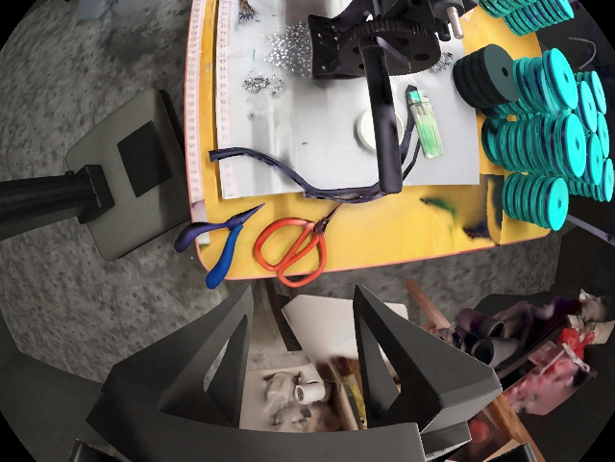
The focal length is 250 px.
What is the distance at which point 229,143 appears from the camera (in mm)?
236

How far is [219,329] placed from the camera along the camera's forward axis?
0.069 metres

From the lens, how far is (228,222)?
0.263 m

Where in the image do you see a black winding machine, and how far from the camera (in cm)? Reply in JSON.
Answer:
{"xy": [384, 53], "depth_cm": 12.0}

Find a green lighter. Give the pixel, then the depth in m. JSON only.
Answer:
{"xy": [420, 112], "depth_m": 0.239}

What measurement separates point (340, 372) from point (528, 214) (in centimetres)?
79.2

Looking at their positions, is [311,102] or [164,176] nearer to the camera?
[311,102]

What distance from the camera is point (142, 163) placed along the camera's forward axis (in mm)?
618

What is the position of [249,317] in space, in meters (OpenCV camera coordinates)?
(-0.027, 0.039, 0.105)

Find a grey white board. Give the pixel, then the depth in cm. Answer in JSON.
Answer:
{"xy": [312, 111], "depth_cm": 23.9}

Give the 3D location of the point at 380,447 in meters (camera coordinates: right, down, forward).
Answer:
(0.013, 0.038, 0.030)

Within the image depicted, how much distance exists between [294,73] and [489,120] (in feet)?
0.947

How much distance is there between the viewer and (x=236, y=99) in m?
0.226

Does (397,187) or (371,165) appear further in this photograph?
(371,165)

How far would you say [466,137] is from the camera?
266 millimetres

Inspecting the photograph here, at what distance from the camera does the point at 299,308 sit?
27.01 inches

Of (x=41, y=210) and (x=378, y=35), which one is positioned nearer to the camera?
(x=378, y=35)

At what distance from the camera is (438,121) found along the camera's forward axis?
0.844 feet

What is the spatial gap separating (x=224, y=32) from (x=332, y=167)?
0.675 ft

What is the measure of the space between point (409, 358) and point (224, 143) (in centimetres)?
24.7

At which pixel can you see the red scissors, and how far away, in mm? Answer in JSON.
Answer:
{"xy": [291, 260], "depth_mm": 284}
